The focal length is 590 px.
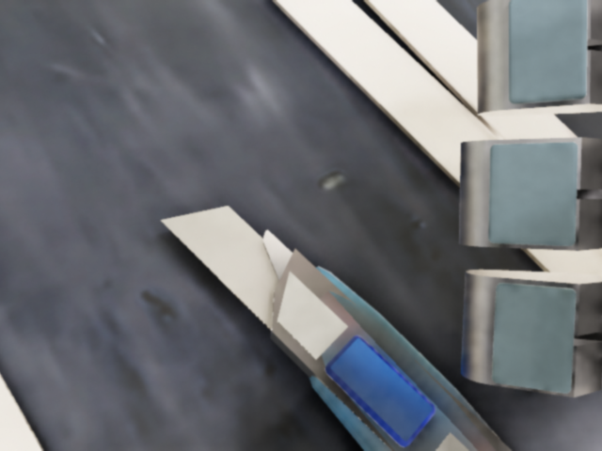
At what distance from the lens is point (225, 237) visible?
17.5 cm

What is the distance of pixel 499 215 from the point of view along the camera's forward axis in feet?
0.42

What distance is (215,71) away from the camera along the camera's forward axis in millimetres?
216

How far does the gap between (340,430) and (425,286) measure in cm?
5.3

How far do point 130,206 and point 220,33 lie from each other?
0.08 meters

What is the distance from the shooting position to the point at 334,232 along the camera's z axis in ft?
0.63

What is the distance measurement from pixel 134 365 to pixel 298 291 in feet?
0.17

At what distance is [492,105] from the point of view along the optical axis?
5.11 inches

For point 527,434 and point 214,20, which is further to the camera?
point 214,20

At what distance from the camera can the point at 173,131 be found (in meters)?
0.20

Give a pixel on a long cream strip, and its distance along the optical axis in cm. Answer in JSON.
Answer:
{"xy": [357, 53], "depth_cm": 22.3}

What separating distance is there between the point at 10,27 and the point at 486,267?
0.19 m

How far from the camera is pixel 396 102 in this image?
214mm

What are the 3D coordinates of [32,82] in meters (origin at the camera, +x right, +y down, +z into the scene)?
(-0.093, -0.050, 0.206)

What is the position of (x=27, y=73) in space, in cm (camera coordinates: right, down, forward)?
(-9.6, -5.3, 20.7)

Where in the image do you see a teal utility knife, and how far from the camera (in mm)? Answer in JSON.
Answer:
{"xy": [348, 353], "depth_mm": 156}

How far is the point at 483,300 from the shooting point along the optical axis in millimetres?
130

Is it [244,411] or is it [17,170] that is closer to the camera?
[244,411]

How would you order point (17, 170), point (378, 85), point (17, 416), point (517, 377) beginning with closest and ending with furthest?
point (517, 377) → point (17, 416) → point (17, 170) → point (378, 85)
